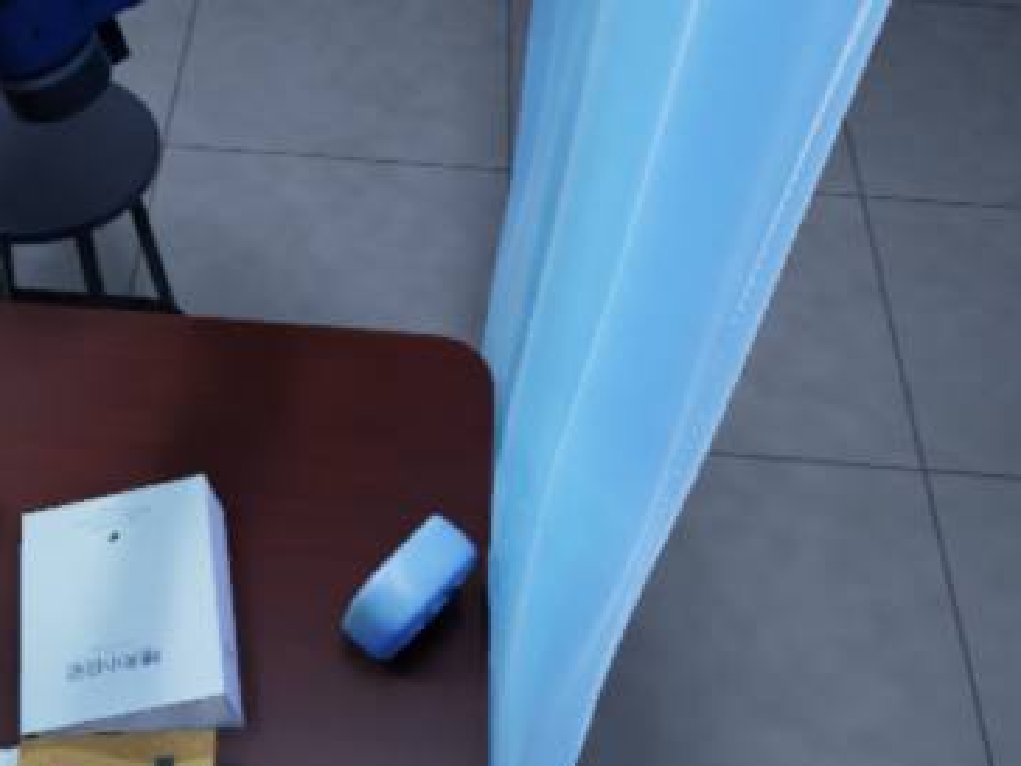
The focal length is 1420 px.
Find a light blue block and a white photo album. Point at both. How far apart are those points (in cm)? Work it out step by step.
Light blue block: at (396, 593), depth ~ 91.2 cm
White photo album: at (113, 585), depth ~ 97.9 cm
Offset in the image plane ~ 19.1 cm
Depth offset = 97.9 - 91.2 = 6.7 cm
Total distance = sqrt(offset in the image plane**2 + depth offset**2) = sqrt(19.1**2 + 6.7**2) = 20.2 cm
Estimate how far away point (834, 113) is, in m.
0.348
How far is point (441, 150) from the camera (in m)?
2.467
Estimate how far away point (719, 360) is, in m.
0.441
